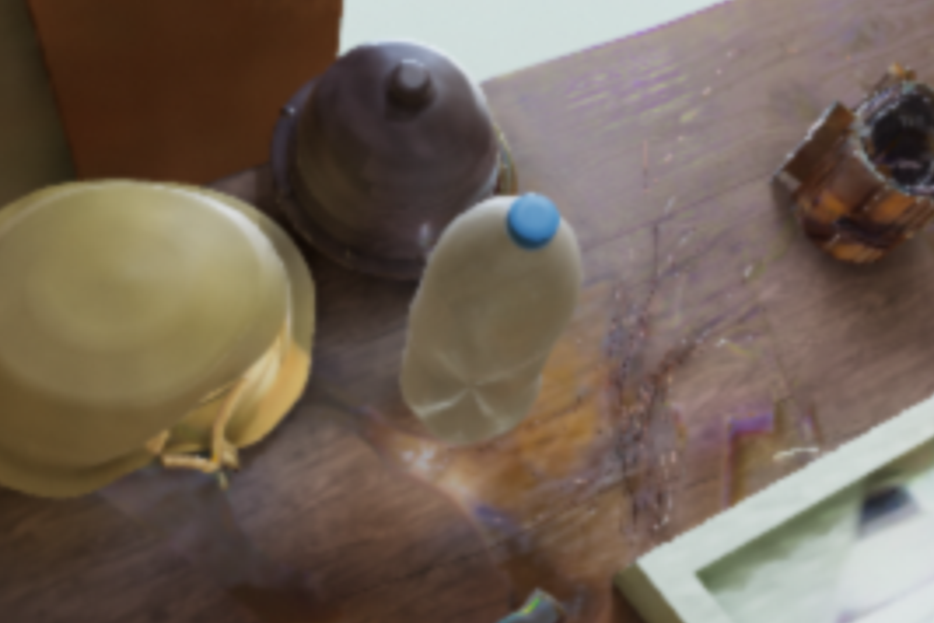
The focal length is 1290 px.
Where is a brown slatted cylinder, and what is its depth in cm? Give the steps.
Pixel: (869, 187)
Edge pixels: (825, 108), (926, 221)
Apparent size = √((926 - 825)² + (221 - 108)²) = 152 px
True size ≈ 12.9 cm
Depth = focal length × true size / apparent size = 1290 × 12.9 / 152 = 109.5 cm
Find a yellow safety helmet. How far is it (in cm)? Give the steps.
Pixel: (131, 355)
Edge pixels: (111, 179), (111, 479)
Apparent size = 479 - 179 = 300 px
True size ≈ 21.1 cm
Depth = focal length × true size / apparent size = 1290 × 21.1 / 300 = 90.7 cm
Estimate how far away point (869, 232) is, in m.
1.116
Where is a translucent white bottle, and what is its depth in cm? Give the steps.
Pixel: (484, 299)
Edge pixels: (417, 292), (552, 349)
Apparent size = √((552 - 417)² + (349 - 292)²) = 147 px
True size ≈ 9.7 cm
Depth = focal length × true size / apparent size = 1290 × 9.7 / 147 = 85.1 cm
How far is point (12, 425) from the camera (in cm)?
86.1
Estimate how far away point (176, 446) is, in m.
0.967
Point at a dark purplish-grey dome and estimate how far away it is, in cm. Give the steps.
Pixel: (390, 113)
Edge pixels: (301, 233), (475, 84)
Apparent size = √((475 - 301)² + (233 - 84)²) = 229 px
True size ≈ 18.4 cm
Depth = focal length × true size / apparent size = 1290 × 18.4 / 229 = 103.7 cm
